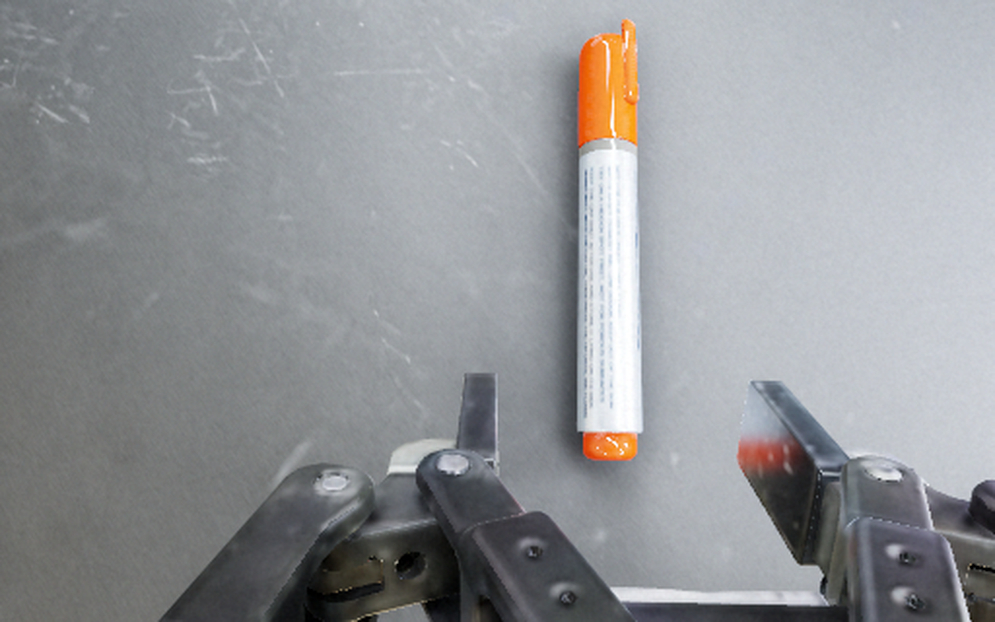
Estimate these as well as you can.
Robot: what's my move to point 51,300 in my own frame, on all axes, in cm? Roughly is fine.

17 left / 0 up / 7 forward

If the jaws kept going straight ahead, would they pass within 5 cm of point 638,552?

No.

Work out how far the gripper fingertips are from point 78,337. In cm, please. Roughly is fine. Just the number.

17

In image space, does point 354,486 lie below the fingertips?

Yes.

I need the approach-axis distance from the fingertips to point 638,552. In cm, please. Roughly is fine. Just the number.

3

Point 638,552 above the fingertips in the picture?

No.

